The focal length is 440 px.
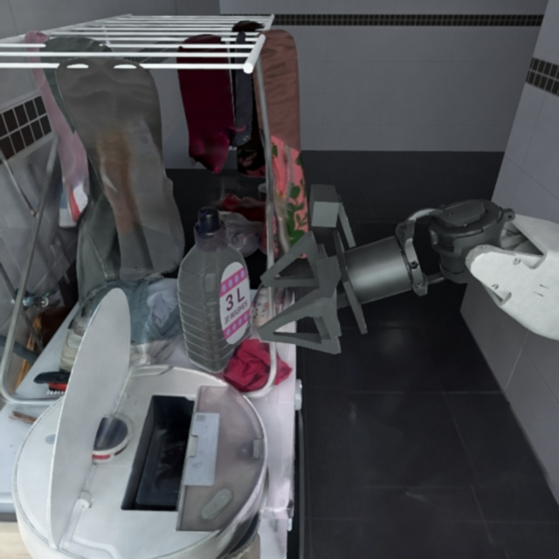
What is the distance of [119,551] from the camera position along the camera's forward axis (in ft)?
1.693

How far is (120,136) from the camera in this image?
0.721 metres

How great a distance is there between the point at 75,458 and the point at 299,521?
569 millimetres

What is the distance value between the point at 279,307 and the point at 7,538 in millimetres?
644

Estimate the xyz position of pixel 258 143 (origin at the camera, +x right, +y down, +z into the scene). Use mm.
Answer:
(-56, -372, 1214)

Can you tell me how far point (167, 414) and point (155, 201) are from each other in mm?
374

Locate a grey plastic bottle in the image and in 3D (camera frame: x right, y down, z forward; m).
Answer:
[212,296], at (-0.119, 0.030, 0.790)

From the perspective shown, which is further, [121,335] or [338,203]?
[121,335]

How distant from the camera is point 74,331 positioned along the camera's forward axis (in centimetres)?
92.9

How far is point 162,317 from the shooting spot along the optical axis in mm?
864

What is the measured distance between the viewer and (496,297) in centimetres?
43.4

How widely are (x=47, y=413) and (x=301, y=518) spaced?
0.574 meters

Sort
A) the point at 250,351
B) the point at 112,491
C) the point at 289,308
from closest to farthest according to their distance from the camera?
1. the point at 289,308
2. the point at 112,491
3. the point at 250,351

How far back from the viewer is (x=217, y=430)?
2.248 ft

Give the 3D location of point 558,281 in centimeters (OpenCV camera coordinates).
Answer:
(25.6, 0.2, 40.7)

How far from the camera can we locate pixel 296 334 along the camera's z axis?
1.438 feet

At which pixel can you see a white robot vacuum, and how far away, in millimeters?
(113, 417), 661 millimeters

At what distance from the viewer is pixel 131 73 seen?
642 mm

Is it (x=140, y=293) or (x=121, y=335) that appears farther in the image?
(x=140, y=293)

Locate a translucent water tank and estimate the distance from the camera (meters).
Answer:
(220, 452), 0.653 meters
